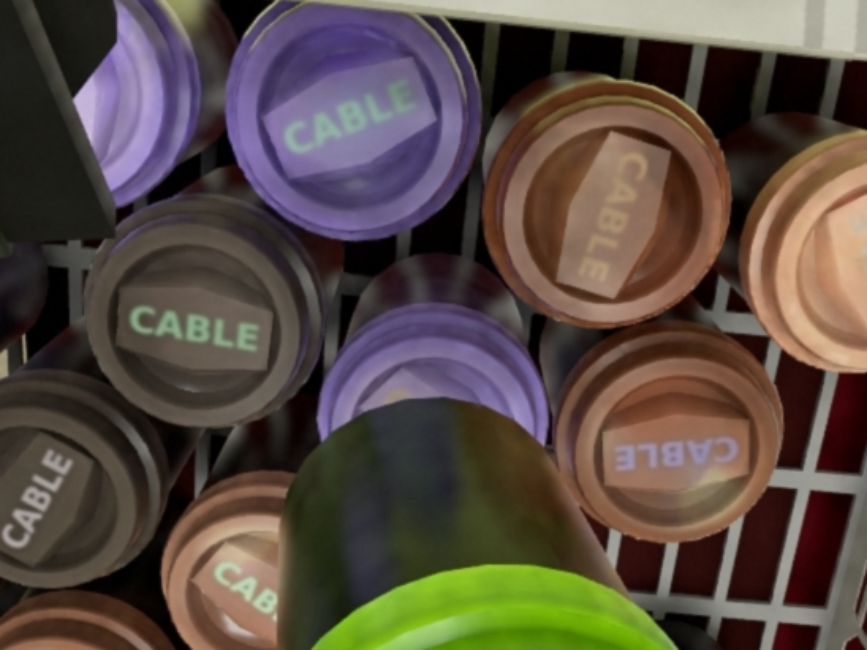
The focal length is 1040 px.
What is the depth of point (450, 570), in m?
0.113
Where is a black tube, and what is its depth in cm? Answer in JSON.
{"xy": [206, 351], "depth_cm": 21.7}
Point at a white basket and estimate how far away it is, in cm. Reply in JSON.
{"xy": [861, 544], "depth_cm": 31.1}
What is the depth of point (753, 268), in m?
0.219
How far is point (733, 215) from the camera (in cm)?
23.8
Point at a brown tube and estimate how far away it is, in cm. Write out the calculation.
Position in the image: (581, 171)
Opposite edges: (606, 76), (606, 326)
Size in the image = 326 - 76 = 250 px
Physical size ≈ 5.0 cm
Distance = focal length × physical size / size in the image = 1040 × 5.0 / 250 = 20.8 cm
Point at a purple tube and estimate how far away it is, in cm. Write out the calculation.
Position in the image: (333, 160)
Opposite edges: (224, 110), (479, 137)
Size in the image = √((479 - 224)² + (137 - 110)²) = 256 px
Physical size ≈ 5.1 cm
Distance = focal length × physical size / size in the image = 1040 × 5.1 / 256 = 20.7 cm
